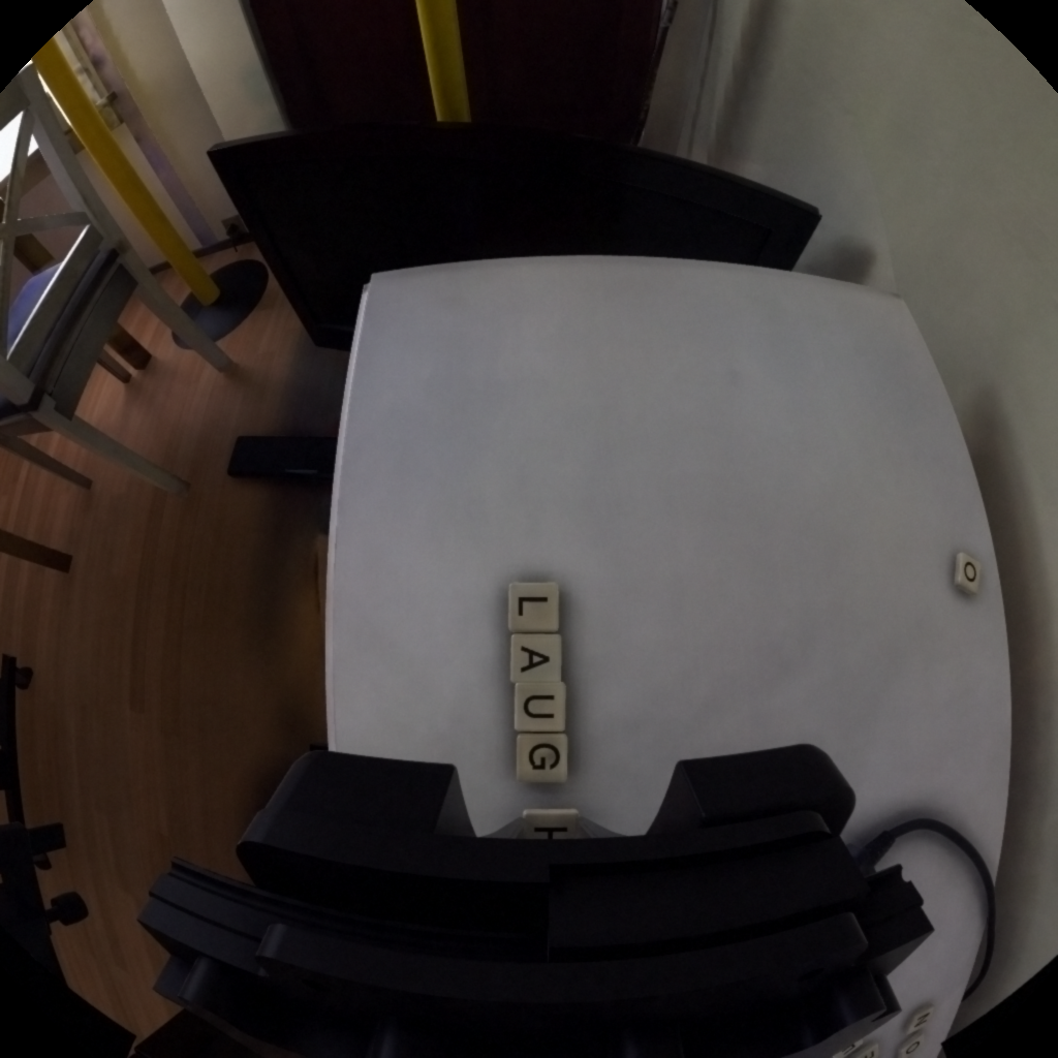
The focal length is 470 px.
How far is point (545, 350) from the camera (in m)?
0.214
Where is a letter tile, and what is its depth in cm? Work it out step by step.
Location: (530, 662)
Endpoints: (510, 658), (561, 658)
Apparent size = 561 − 510 = 51 px
True size ≈ 1.9 cm
Depth = focal length × true size / apparent size = 470 × 1.9 / 51 = 17.5 cm
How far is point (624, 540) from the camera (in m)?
0.188
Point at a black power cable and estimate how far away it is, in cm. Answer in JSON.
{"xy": [869, 851], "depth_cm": 13.3}
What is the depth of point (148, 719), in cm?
72.1
